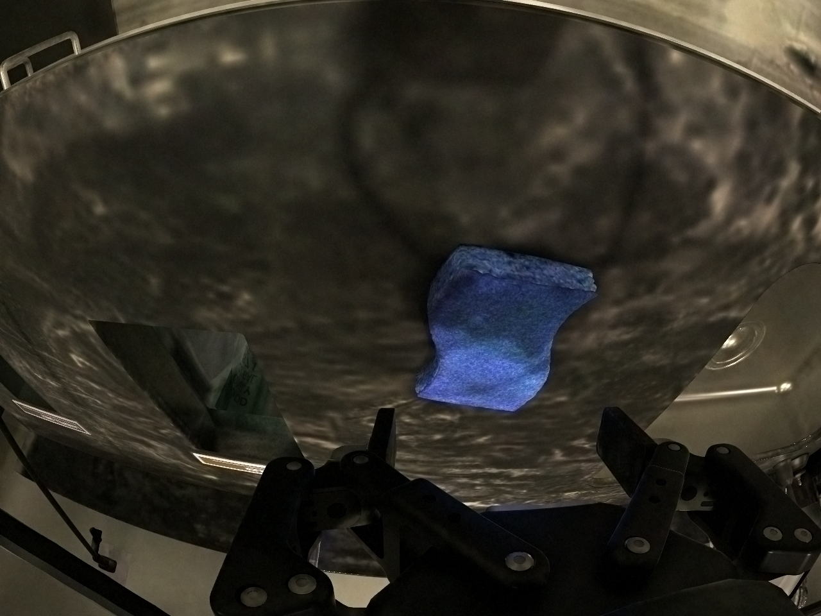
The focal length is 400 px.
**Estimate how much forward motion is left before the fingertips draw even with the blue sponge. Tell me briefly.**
3.0 centimetres.

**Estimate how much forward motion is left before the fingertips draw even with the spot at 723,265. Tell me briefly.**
2.8 centimetres.

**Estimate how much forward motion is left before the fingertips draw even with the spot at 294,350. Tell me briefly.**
7.7 centimetres.

